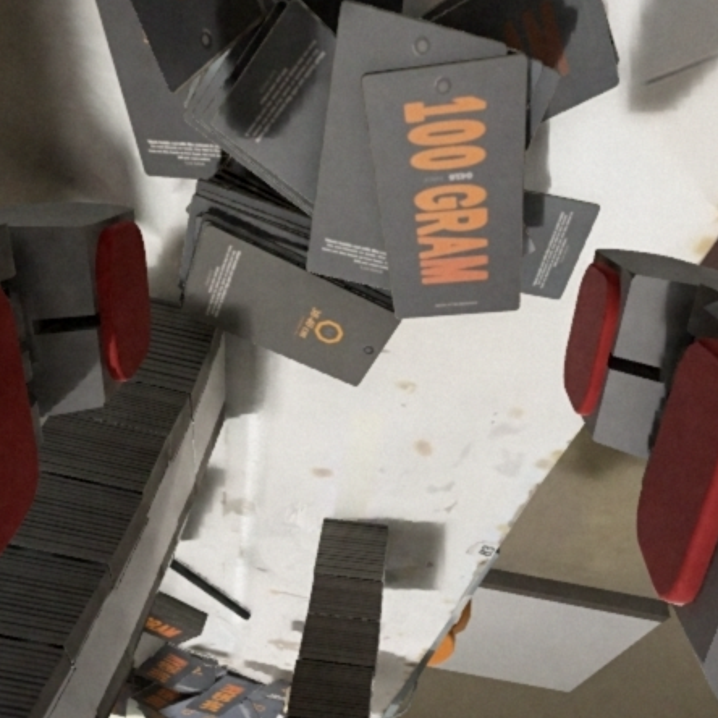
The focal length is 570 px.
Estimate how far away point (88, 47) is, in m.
0.23
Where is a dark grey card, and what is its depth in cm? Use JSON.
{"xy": [458, 246], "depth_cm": 20.9}
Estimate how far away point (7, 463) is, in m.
0.07
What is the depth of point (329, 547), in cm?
42.2
